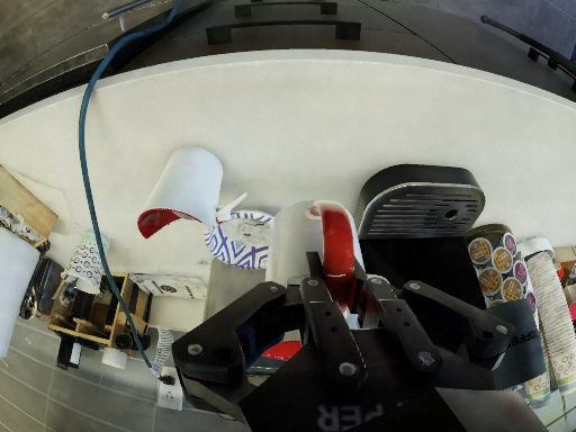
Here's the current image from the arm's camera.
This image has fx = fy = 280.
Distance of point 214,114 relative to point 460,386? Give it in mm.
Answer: About 314 millimeters.
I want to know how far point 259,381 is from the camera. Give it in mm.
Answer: Depth: 476 millimeters.
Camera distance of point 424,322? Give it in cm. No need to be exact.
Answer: 12 centimeters.
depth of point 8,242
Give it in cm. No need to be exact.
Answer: That's 40 centimeters.
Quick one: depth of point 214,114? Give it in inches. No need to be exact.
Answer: It's about 11 inches away.
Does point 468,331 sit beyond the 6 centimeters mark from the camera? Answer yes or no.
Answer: yes
